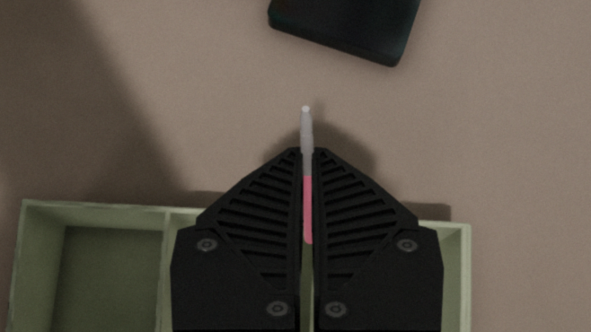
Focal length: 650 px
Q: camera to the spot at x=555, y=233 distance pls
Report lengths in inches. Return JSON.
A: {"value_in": 15.1}
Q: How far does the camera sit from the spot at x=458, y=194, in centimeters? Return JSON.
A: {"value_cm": 38.9}
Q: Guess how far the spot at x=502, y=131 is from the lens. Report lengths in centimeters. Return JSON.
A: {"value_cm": 40.0}
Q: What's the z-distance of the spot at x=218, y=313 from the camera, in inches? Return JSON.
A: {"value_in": 5.2}
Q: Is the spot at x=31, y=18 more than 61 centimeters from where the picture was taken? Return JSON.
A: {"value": false}
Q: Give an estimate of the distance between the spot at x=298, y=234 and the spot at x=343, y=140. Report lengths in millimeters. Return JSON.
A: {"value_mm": 246}
